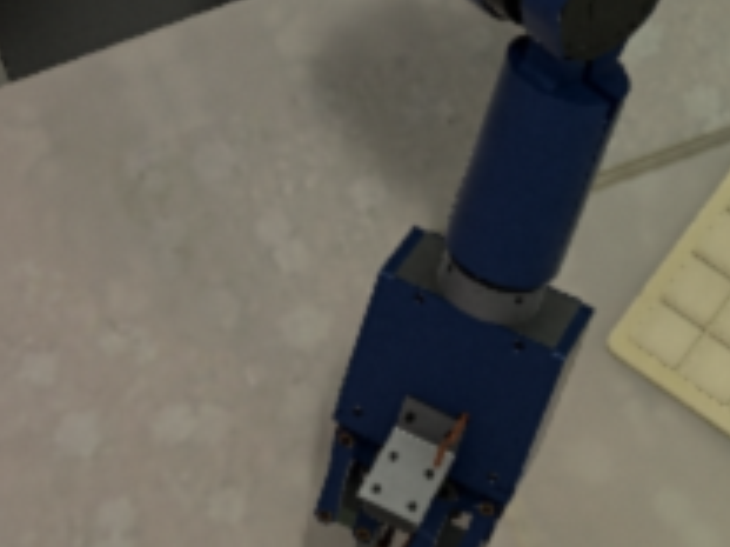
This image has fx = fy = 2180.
What's the z-distance of point (361,538) from the camera? Answer: The depth is 0.941 metres.
Which lies at a shorter distance from the camera: point (354,382) or point (721,301)? Answer: Point (354,382) is closer to the camera.
For this image, determine the depth of point (389,485). Answer: Roughly 0.881 metres from the viewpoint.
